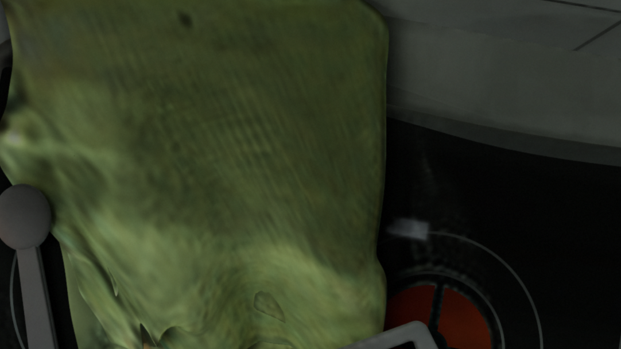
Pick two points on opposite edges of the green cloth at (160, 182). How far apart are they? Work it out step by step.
Real span ~ 14.7 cm
Opposite edges: (10, 182), (384, 184)
Span in pixels = sqrt((384 - 10)**2 + (184 - 182)**2) = 374 px
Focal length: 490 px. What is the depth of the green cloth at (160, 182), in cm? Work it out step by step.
Distance = focal length * real span / span in pixels = 490 * 14.7 / 374 = 19.3 cm
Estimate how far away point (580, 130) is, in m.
0.201
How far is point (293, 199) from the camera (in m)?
0.182
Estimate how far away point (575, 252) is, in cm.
19.5
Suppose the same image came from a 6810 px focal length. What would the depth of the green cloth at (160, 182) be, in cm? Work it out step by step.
Distance = focal length * real span / span in pixels = 6810 * 14.7 / 374 = 267.7 cm
